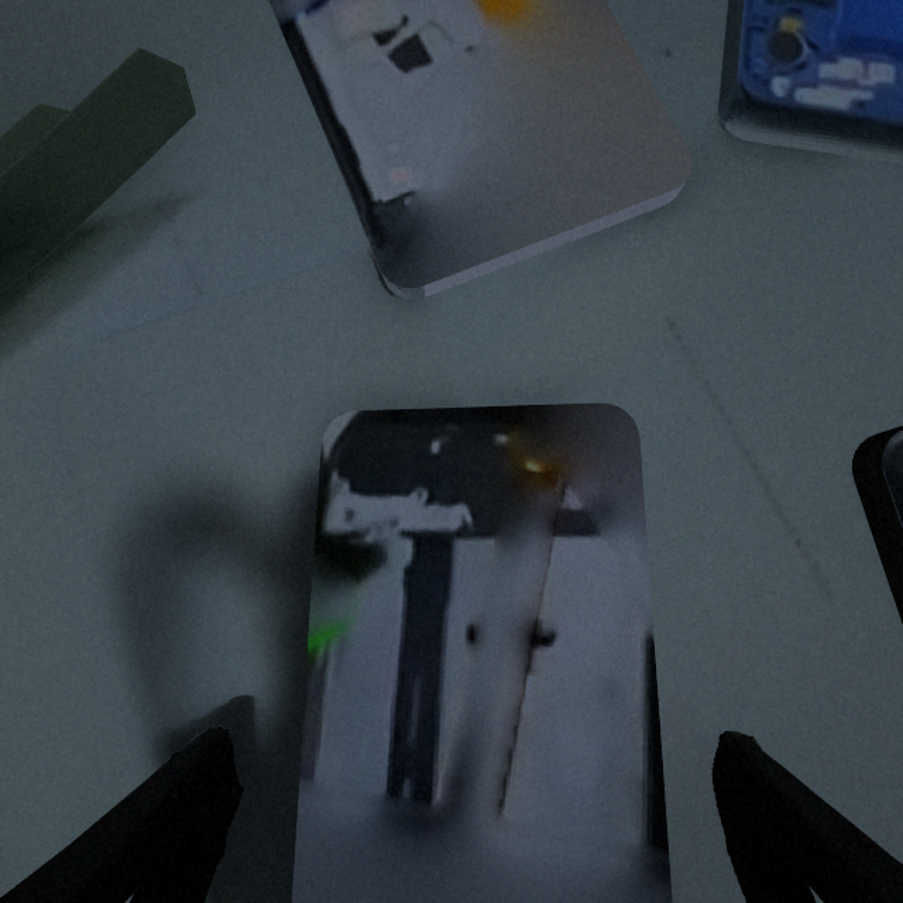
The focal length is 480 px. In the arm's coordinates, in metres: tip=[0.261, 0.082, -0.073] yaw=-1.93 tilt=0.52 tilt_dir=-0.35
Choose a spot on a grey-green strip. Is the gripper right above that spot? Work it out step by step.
Grey-green strip: pixel (47, 179)
Spot straight below the gripper: (471, 735)
Offset right in the picture ~ -0.098 m
Offset up in the picture ~ 0.122 m
Picture right, in the arm's axes = (cos(yaw), sin(yaw)) = (cos(-1.93), sin(-1.93)) = (-0.352, -0.936)
Picture up, in the arm's axes = (-sin(yaw), cos(yaw)) = (0.936, -0.352)
Move = offset right * picture right + offset up * picture up = -0.098 * (-0.352, -0.936) + 0.122 * (0.936, -0.352) = (0.149, 0.049) m
Target = tip + move = (0.261, 0.082) + (0.149, 0.049) = (0.410, 0.131) m
Distance to move = sqrt(0.149**2 + 0.049**2) = 0.157 m
Lined up (within 0.02 m)? 0.157 >= 0.02, so no
